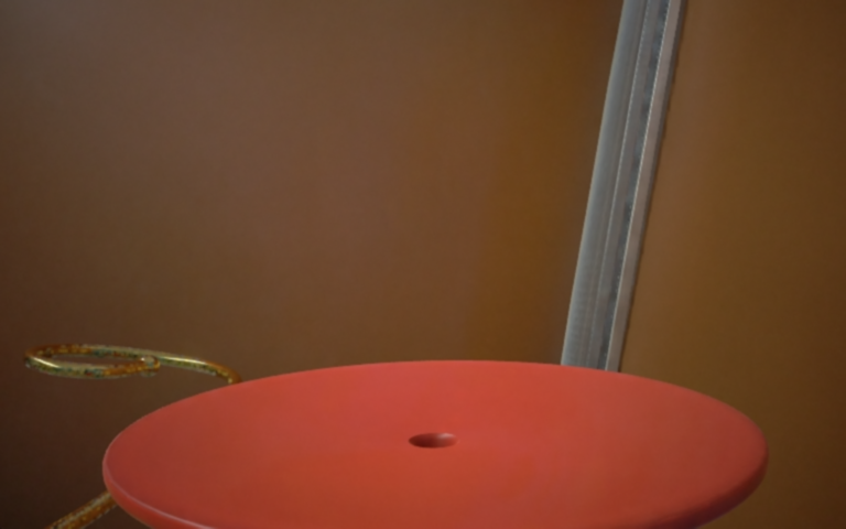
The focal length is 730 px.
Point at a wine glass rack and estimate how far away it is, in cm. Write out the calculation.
Location: (39, 359)
Endpoints: (22, 358), (229, 367)
Size in pixels = √((229 − 22)² + (367 − 358)²) = 207 px
True size ≈ 5.3 cm
Distance from the camera = focal length × true size / size in pixels = 730 × 5.3 / 207 = 18.7 cm
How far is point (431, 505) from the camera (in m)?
0.064
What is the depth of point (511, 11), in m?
0.650
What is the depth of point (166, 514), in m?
0.061
